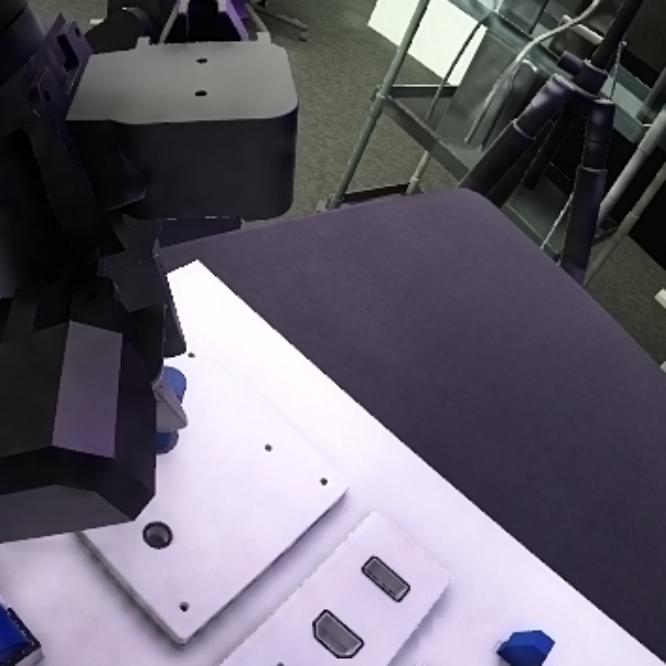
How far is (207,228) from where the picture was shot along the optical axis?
0.451 m

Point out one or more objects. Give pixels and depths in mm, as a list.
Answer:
- cart (401, 100): 1619 mm

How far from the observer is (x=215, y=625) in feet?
0.764

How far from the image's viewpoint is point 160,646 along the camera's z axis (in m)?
0.219

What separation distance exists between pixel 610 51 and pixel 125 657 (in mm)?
725

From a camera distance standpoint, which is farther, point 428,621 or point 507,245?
point 507,245

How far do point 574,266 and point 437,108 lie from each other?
3.536 ft

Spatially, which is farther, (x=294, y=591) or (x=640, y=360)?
(x=640, y=360)

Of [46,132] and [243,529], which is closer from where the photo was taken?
[46,132]

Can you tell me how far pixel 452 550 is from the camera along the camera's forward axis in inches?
11.62

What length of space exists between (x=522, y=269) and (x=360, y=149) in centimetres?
121.3

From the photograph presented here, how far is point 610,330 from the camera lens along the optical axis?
19.33 inches

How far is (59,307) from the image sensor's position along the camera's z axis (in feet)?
0.536

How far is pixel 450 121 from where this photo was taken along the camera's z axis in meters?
1.473

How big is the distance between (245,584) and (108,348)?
144mm

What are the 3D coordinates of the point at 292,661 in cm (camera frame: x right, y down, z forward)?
(-1.5, 12.9, 22.5)

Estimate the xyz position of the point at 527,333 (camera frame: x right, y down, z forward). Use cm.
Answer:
(14.2, 0.2, 44.6)

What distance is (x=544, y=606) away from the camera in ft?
0.946
